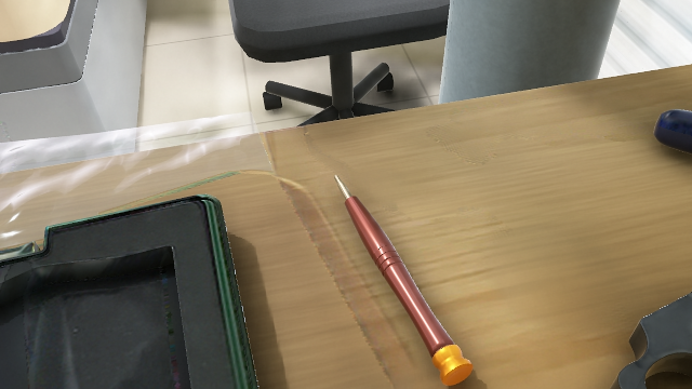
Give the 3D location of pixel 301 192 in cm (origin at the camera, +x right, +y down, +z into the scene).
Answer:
(-2.0, -0.1, 26.7)

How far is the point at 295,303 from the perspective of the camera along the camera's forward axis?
0.740 ft

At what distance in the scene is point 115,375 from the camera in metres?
0.199

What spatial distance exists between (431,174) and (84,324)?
0.517 ft

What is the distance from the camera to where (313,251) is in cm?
24.3

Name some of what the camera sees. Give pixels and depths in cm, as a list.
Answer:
- red precision screwdriver [451, 362]: 19.3 cm

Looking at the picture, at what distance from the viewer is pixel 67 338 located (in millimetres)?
210

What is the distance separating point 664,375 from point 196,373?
15.6 cm

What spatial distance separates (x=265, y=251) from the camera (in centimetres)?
24.4

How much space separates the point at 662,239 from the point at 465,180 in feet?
0.273

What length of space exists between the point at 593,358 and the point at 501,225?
66 millimetres

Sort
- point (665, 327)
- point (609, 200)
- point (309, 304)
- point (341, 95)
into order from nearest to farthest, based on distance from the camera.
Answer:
point (665, 327) < point (309, 304) < point (609, 200) < point (341, 95)

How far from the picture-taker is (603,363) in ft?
0.664

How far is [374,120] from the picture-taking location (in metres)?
0.302

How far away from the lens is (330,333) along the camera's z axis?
0.215m

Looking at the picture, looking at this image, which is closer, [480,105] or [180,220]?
[180,220]

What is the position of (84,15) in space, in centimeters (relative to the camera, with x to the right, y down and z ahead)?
(-53.9, -36.9, 121.4)

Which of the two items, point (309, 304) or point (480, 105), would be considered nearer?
point (309, 304)
